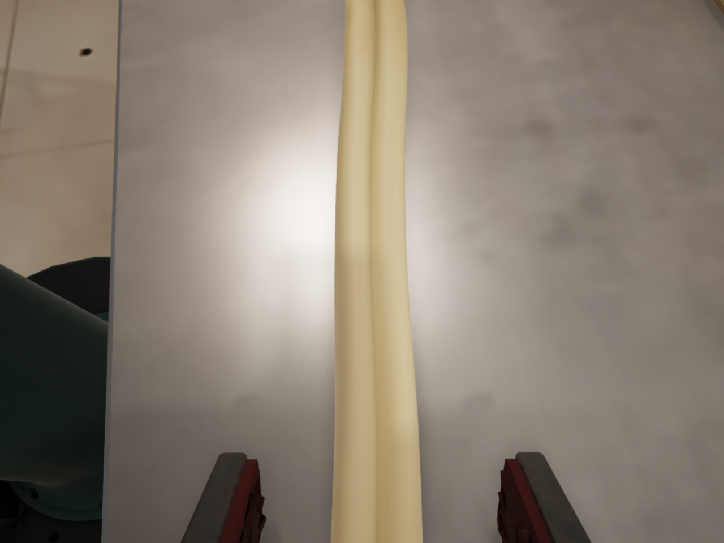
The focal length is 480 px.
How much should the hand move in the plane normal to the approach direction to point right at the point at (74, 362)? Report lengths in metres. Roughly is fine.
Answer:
0.24 metres to the left; 0.13 metres down
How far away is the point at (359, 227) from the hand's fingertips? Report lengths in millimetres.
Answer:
About 65 millimetres
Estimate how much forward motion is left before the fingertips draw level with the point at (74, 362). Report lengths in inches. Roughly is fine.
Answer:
About 11 inches
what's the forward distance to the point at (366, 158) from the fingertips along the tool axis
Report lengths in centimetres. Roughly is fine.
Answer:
About 7 centimetres
